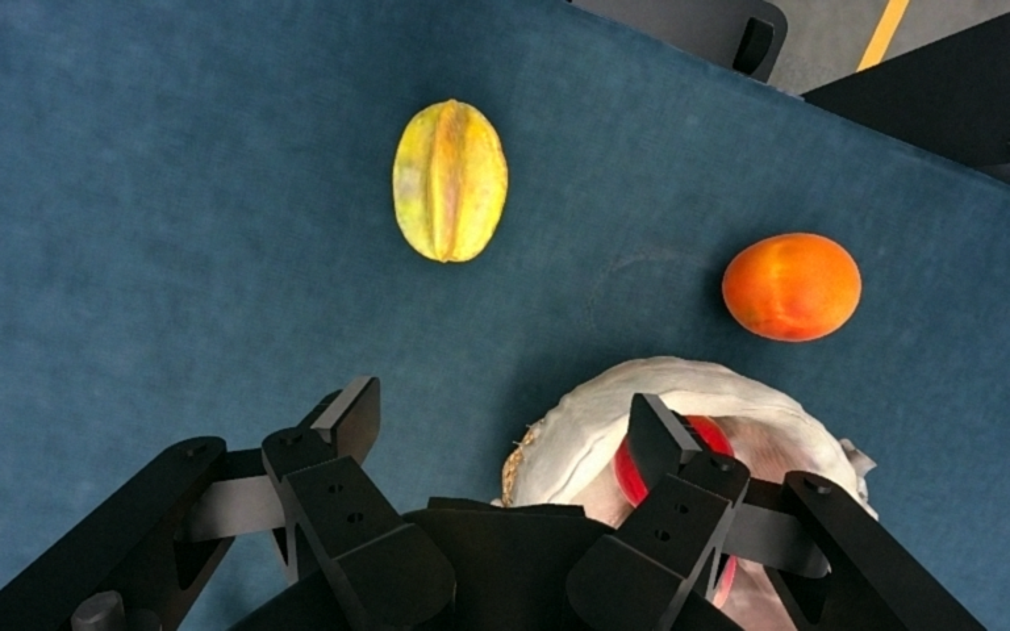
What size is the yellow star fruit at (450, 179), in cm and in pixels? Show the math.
True size ≈ 9.1 cm
Edges: (450, 99), (450, 259)
Apparent size = 259 - 99 = 160 px
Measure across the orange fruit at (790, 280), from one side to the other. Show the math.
True size ≈ 7.0 cm
Edges: (785, 234), (797, 340)
Apparent size = √((797 - 785)² + (340 - 234)²) = 107 px
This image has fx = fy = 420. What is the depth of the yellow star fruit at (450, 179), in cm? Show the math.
Depth = focal length · true size / apparent size = 420 · 9.1 / 160 = 23.9 cm
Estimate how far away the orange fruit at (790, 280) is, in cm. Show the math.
Depth = focal length · true size / apparent size = 420 · 7.0 / 107 = 27.5 cm
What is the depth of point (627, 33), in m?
0.287
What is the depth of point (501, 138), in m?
0.296
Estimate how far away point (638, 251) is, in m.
0.320
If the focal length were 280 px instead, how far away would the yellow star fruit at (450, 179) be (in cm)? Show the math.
Depth = focal length · true size / apparent size = 280 · 9.1 / 160 = 15.9 cm
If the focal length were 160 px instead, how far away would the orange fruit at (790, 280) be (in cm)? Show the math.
Depth = focal length · true size / apparent size = 160 · 7.0 / 107 = 10.5 cm
